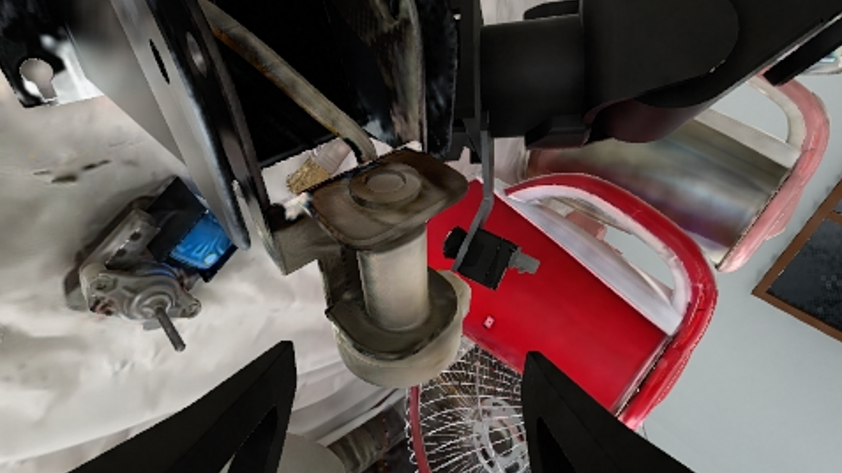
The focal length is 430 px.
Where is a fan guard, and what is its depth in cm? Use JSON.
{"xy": [424, 470], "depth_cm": 44.3}
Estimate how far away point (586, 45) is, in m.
0.184
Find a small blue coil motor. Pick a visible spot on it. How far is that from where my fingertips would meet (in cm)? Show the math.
Where the fingertips would meet: at (409, 366), depth ≈ 10.7 cm
Small blue coil motor: at (140, 258), depth ≈ 22.4 cm
Ahead = object depth − fingertip depth = 22.4 − 10.7 = 11.7 cm
Right of the fingertips ≈ -14.2 cm
Down from the fingertips ≈ -1.5 cm
Total distance = √(ahead² + right² + down²) = √(11.7² + (-14.2)² + (-1.5)²) = 18.5 cm
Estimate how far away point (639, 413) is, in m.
0.333
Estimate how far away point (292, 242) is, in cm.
9.4
